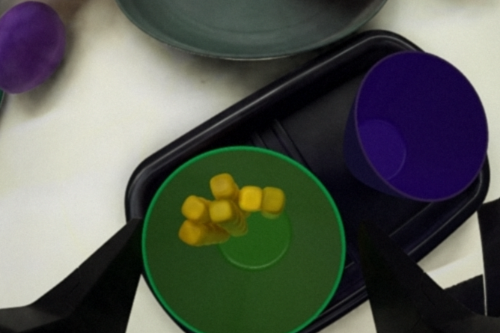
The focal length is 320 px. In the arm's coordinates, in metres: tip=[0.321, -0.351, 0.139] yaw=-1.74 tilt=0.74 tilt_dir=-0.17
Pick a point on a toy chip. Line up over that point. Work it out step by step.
Toy chip: at (229, 218)
Going straight down, the gripper lands at: (256, 221)
Offset right in the picture ≈ -0.011 m
Offset up in the picture ≈ 0.004 m
Picture right, in the arm's axes = (cos(yaw), sin(yaw)) = (cos(-1.74), sin(-1.74)) = (-0.168, -0.986)
Picture up, in the arm's axes = (-sin(yaw), cos(yaw)) = (0.986, -0.168)
Move = offset right * picture right + offset up * picture up = -0.011 * (-0.168, -0.986) + 0.004 * (0.986, -0.168) = (0.006, 0.010) m
Goal = tip + move = (0.321, -0.351) + (0.006, 0.010) = (0.327, -0.341) m
Length of the move = sqrt(0.006^2 + 0.010^2) = 0.012 m
Already lined up (within 0.02 m)? 0.012 < 0.02, so yes
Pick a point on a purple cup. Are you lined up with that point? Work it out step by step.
Purple cup: at (412, 142)
Going straight down, the gripper lands at: (256, 221)
Offset right in the picture ≈ 0.111 m
Offset up in the picture ≈ 0.051 m
Picture right, in the arm's axes = (cos(yaw), sin(yaw)) = (cos(-1.74), sin(-1.74)) = (-0.168, -0.986)
Picture up, in the arm's axes = (-sin(yaw), cos(yaw)) = (0.986, -0.168)
Move = offset right * picture right + offset up * picture up = 0.111 * (-0.168, -0.986) + 0.051 * (0.986, -0.168) = (0.032, -0.118) m
Goal = tip + move = (0.321, -0.351) + (0.032, -0.118) = (0.353, -0.469) m
Length of the move = sqrt(0.032^2 + (-0.118)^2) = 0.122 m
Lined up (within 0.02 m)? 0.122 >= 0.02, so no
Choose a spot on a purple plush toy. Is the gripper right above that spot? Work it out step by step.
Purple plush toy: at (42, 33)
Going straight down, the gripper lands at: (256, 221)
Offset right in the picture ≈ -0.171 m
Offset up in the picture ≈ 0.134 m
Picture right, in the arm's axes = (cos(yaw), sin(yaw)) = (cos(-1.74), sin(-1.74)) = (-0.168, -0.986)
Picture up, in the arm's axes = (-sin(yaw), cos(yaw)) = (0.986, -0.168)
Move = offset right * picture right + offset up * picture up = -0.171 * (-0.168, -0.986) + 0.134 * (0.986, -0.168) = (0.161, 0.146) m
Goal = tip + move = (0.321, -0.351) + (0.161, 0.146) = (0.482, -0.205) m
Length of the move = sqrt(0.161^2 + 0.146^2) = 0.217 m
Lined up (within 0.02 m)? 0.217 >= 0.02, so no
